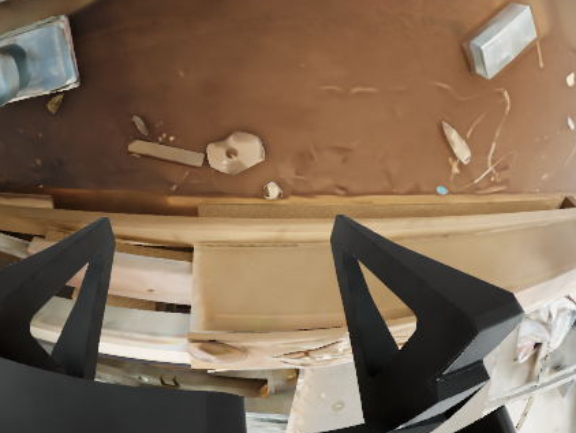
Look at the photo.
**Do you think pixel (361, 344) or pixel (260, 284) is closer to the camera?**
Pixel (361, 344)

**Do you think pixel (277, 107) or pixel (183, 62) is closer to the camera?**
Pixel (183, 62)

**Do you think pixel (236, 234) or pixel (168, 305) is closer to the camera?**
Pixel (236, 234)

